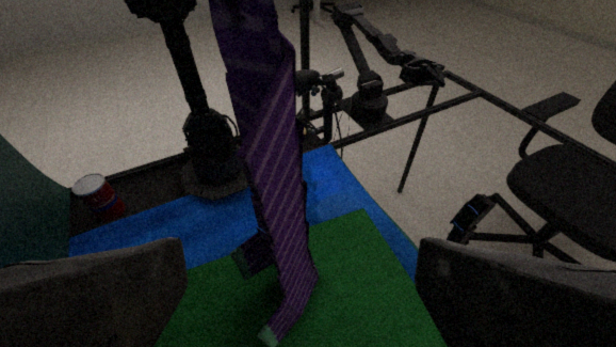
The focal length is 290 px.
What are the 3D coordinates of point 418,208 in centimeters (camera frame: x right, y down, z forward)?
(62.7, 20.1, 163.5)

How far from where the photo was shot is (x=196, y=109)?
25.26 inches

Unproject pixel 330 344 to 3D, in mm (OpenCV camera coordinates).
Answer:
(35, 266, 447)

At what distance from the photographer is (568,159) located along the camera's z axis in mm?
1215

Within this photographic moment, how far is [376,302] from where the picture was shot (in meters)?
0.489

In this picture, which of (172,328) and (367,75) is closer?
(172,328)

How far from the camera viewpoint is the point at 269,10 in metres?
0.152

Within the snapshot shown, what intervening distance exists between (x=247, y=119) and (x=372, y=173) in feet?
5.399

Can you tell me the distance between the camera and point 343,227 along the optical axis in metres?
0.592

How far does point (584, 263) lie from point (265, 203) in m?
1.878

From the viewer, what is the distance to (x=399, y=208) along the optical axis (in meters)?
1.636

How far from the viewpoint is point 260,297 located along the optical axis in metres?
0.496

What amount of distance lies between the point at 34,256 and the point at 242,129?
0.587 metres

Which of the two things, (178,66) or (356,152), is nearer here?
(178,66)

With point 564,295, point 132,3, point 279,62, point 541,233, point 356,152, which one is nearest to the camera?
point 564,295

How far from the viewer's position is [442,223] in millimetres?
1565

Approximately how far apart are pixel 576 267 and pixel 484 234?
1.614 meters

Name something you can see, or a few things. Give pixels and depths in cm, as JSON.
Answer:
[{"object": "can", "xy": [97, 190], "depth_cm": 64.3}]
